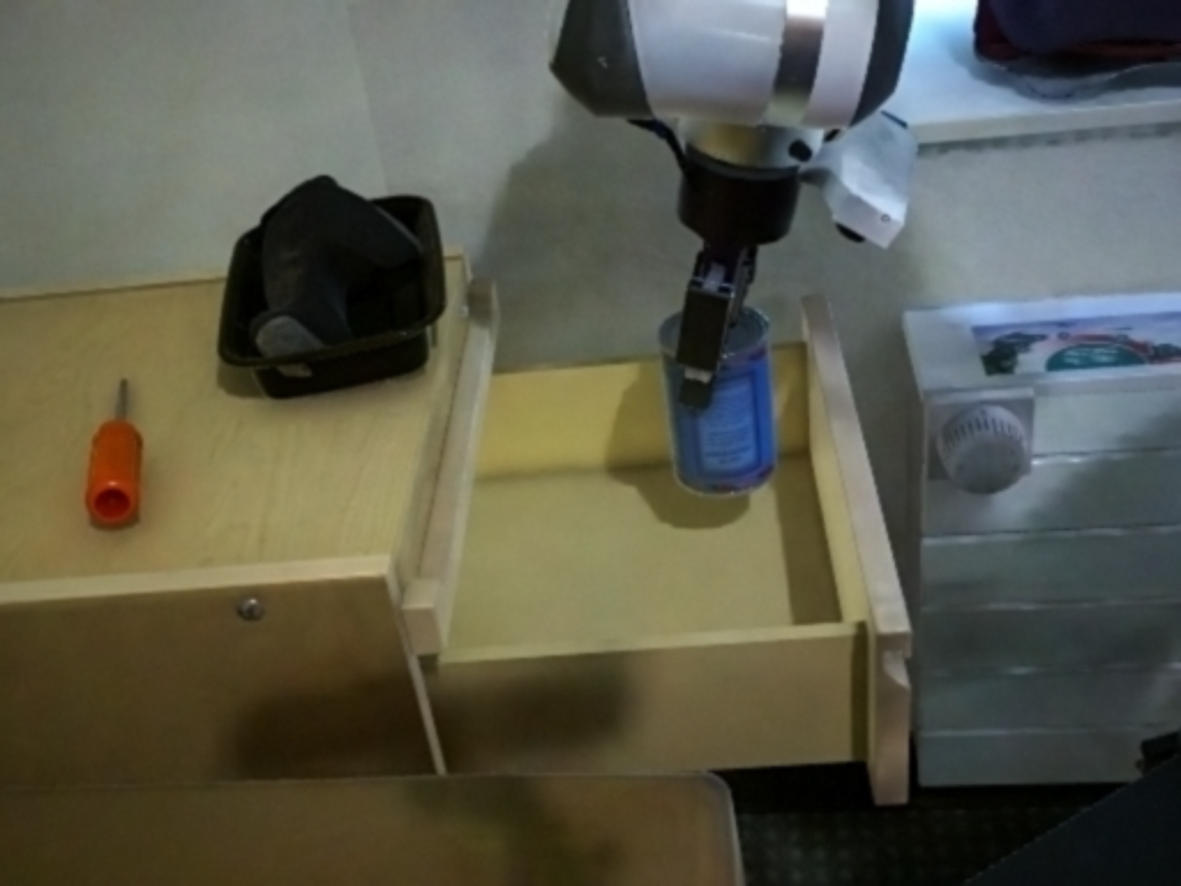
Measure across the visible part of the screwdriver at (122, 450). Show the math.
True size ≈ 3.0 cm
Opposite edges: (92, 449), (143, 452)
Apparent size = √((143 − 92)² + (452 − 449)²) = 51 px
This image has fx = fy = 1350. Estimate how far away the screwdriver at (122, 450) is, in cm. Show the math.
Distance from the camera = focal length × true size ÷ apparent size = 1350 × 3.0 ÷ 51 = 79.4 cm
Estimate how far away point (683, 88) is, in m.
0.669
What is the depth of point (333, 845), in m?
0.614
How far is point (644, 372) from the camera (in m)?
1.049
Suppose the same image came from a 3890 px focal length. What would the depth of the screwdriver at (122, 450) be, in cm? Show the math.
Distance from the camera = focal length × true size ÷ apparent size = 3890 × 3.0 ÷ 51 = 228.8 cm
